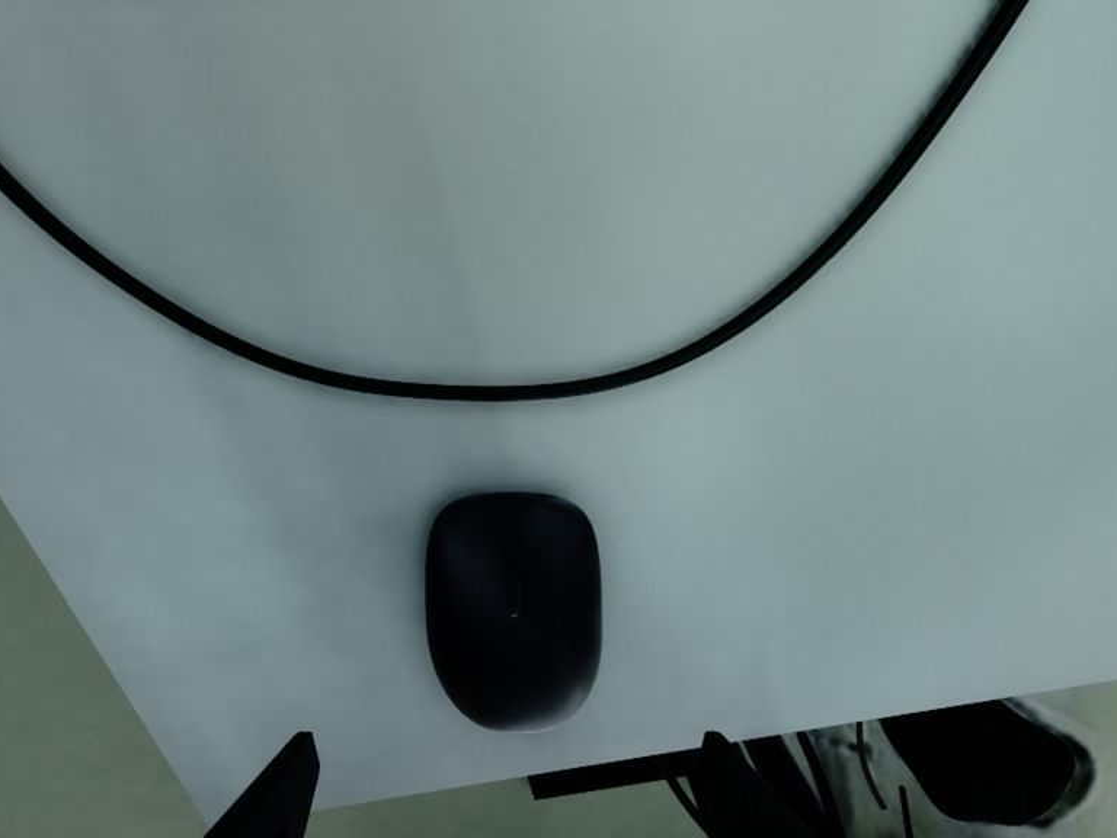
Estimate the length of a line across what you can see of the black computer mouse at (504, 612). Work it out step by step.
Actual size ~ 6.6 cm
Opposite edges: (426, 612), (601, 612)
Size in pixels = 601 - 426 = 175 px
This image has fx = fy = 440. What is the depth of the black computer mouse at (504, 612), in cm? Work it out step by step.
Distance from the camera = focal length * actual size / size in pixels = 440 * 6.6 / 175 = 16.6 cm
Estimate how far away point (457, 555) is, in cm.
15.3
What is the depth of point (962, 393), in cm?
16.0
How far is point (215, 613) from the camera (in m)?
0.189
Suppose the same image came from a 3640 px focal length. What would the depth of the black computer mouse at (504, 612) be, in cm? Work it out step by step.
Distance from the camera = focal length * actual size / size in pixels = 3640 * 6.6 / 175 = 137.3 cm
